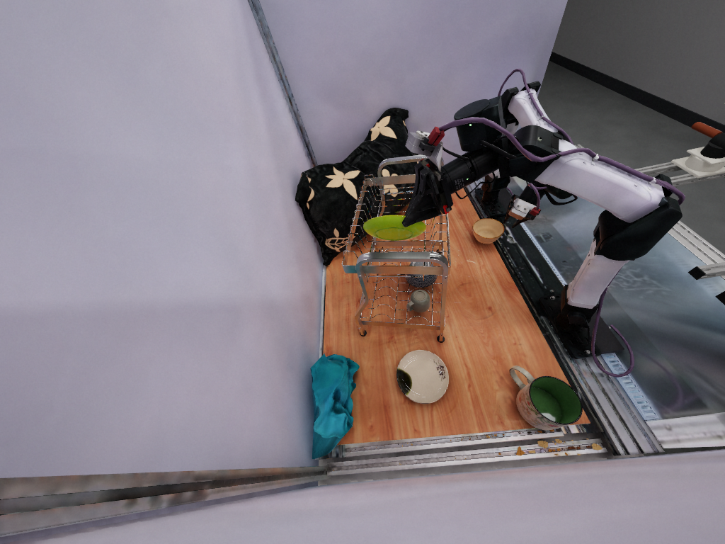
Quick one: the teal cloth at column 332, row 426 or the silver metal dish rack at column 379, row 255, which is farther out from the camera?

Comparing the silver metal dish rack at column 379, row 255 with the teal cloth at column 332, row 426, the object at greater depth is the teal cloth.

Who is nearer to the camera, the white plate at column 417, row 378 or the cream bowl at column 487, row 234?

Comparing how far the white plate at column 417, row 378 and the cream bowl at column 487, row 234 are from the camera, the nearer is the white plate.

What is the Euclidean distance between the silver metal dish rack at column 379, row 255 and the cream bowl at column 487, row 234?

The Euclidean distance from the silver metal dish rack at column 379, row 255 to the cream bowl at column 487, row 234 measures 69.4 cm.

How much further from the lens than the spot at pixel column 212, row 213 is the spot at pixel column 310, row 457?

Compared with the spot at pixel column 212, row 213, the spot at pixel column 310, row 457 is farther from the lens by 22.3 cm.

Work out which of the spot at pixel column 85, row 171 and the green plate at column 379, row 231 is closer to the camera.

In the depth comparison of the spot at pixel column 85, row 171 and the green plate at column 379, row 231, the closer one is the spot at pixel column 85, row 171.

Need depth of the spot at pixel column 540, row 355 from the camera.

The photo places the spot at pixel column 540, row 355 at a depth of 72.5 cm.

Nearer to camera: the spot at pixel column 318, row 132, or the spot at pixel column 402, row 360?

Out of the spot at pixel column 318, row 132 and the spot at pixel column 402, row 360, closest to the camera is the spot at pixel column 402, row 360.

